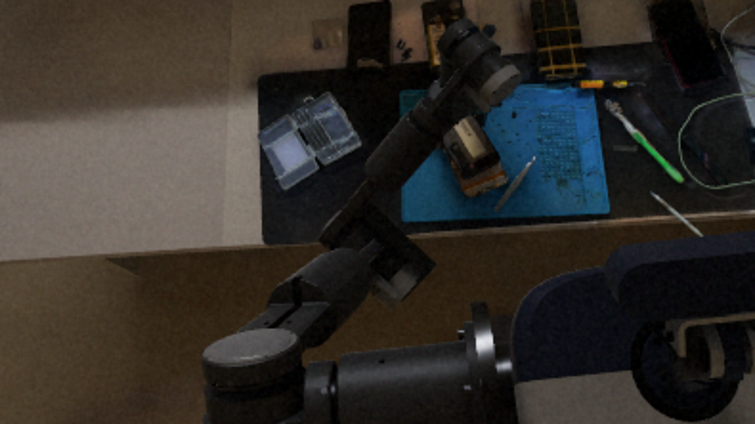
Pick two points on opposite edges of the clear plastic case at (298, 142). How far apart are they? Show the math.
Real span ~ 15.0 cm
Edge pixels: (269, 160), (345, 115)
Span in the image = sqrt((345 - 269)**2 + (160 - 115)**2) = 88 px
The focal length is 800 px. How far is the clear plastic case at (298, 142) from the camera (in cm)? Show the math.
Depth = focal length * real span / span in the image = 800 * 15.0 / 88 = 136.4 cm
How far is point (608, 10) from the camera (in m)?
1.43
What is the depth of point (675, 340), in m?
0.55
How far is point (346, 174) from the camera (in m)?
1.34
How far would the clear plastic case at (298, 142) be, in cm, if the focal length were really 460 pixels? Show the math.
Depth = focal length * real span / span in the image = 460 * 15.0 / 88 = 78.4 cm
